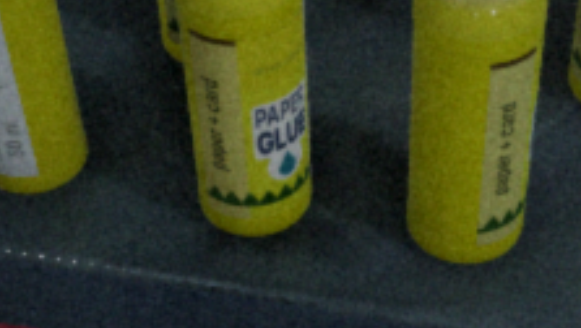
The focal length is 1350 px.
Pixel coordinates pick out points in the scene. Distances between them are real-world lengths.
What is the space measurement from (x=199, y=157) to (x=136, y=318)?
5.3cm

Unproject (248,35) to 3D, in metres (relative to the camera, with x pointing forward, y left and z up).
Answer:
(0.332, 0.010, 0.032)

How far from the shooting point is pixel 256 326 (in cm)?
37.8

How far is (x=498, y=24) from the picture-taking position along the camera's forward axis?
314 millimetres

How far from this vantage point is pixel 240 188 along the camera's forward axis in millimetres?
369

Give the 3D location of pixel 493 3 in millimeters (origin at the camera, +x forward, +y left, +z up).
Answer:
(313, -48, 37)

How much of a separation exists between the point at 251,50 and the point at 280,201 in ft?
0.183

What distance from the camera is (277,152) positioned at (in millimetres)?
362

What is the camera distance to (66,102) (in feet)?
1.267

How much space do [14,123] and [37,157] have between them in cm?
1.5

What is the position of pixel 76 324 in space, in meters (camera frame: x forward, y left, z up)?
(0.397, 0.062, -0.047)

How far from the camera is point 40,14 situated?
0.361 meters

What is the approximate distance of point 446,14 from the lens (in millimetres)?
317

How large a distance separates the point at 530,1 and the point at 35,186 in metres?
0.160

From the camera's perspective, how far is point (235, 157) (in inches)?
14.19

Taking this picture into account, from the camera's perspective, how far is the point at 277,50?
1.110ft

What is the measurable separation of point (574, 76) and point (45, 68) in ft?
0.532
